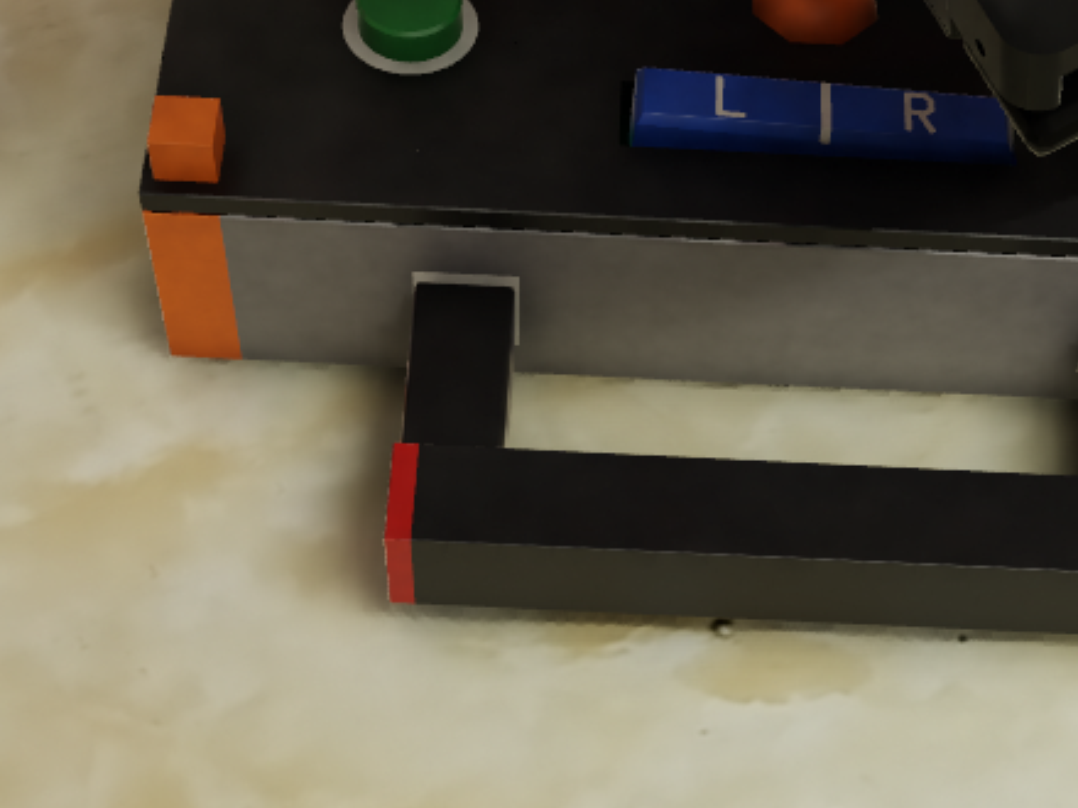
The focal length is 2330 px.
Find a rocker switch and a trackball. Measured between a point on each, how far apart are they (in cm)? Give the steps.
Rocker switch: at (731, 116), depth ≈ 36.4 cm
Trackball: at (814, 11), depth ≈ 37.9 cm
Gap in the image plane ≈ 2.5 cm
Depth gap = 37.9 - 36.4 = 1.5 cm
Distance = √(gap in the image plane² + depth gap²) = √(2.5² + 1.5²) = 2.9 cm
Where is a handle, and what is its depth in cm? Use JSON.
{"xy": [991, 547], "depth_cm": 35.0}
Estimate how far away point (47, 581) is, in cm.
36.9
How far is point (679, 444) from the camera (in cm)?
38.9
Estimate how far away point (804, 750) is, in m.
0.361
